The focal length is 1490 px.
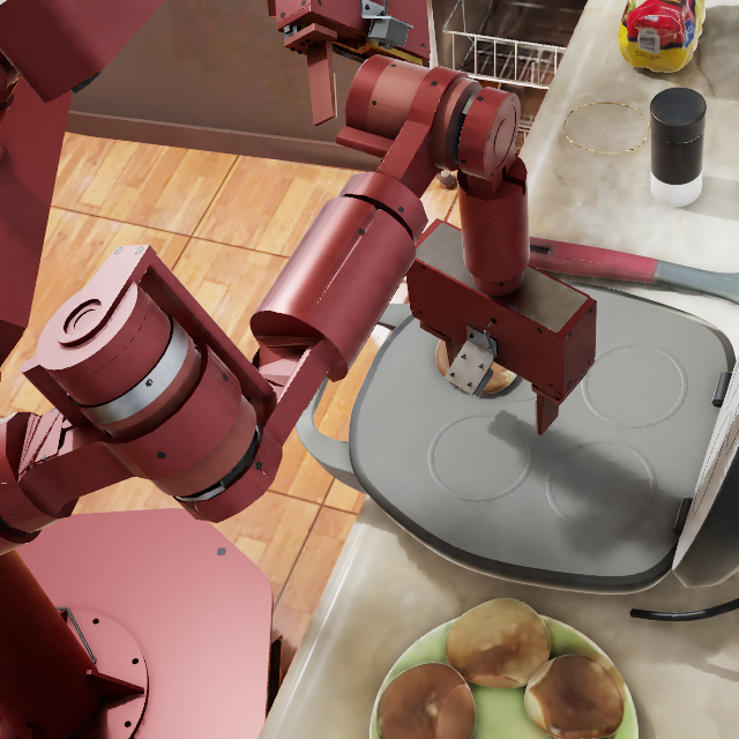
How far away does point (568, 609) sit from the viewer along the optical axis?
3.874ft

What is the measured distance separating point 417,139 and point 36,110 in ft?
1.285

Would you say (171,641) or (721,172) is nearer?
(721,172)

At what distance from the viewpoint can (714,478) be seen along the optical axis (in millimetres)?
1026

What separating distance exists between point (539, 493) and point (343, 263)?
374mm

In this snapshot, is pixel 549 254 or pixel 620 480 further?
pixel 549 254

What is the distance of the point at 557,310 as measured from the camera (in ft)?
3.436

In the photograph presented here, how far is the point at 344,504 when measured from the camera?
7.670 feet

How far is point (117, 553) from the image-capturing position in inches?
81.47

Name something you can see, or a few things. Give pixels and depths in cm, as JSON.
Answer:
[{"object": "spatula", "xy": [570, 255], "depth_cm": 136.9}, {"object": "brown cake", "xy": [495, 637], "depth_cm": 114.9}, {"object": "black cord", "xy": [670, 616], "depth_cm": 112.1}, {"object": "spice jar", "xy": [678, 186], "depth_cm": 138.4}]

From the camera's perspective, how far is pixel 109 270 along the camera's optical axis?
788 millimetres

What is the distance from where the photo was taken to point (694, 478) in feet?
3.828

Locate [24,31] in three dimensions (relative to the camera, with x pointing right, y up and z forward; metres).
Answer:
(-0.223, 0.218, 0.964)

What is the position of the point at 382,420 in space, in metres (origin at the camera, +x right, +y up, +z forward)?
(0.011, -0.043, 1.243)

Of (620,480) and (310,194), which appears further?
(310,194)

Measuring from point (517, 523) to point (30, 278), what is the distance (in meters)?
0.416

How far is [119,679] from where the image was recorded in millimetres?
1906

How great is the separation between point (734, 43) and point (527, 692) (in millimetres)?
744
